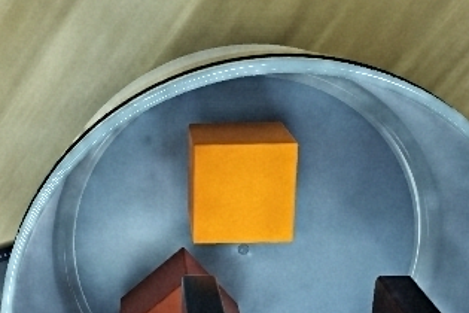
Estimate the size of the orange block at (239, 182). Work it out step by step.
True size ≈ 2.8 cm
Edge pixels: (187, 182), (296, 182)
Apparent size = 296 - 187 = 109 px
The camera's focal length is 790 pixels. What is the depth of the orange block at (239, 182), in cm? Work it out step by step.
Distance = focal length × true size / apparent size = 790 × 2.8 / 109 = 20.3 cm
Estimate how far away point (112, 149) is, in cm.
22.3
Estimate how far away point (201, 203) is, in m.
0.202
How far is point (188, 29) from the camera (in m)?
0.213
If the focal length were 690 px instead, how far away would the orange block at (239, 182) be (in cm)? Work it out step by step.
Distance = focal length × true size / apparent size = 690 × 2.8 / 109 = 17.7 cm
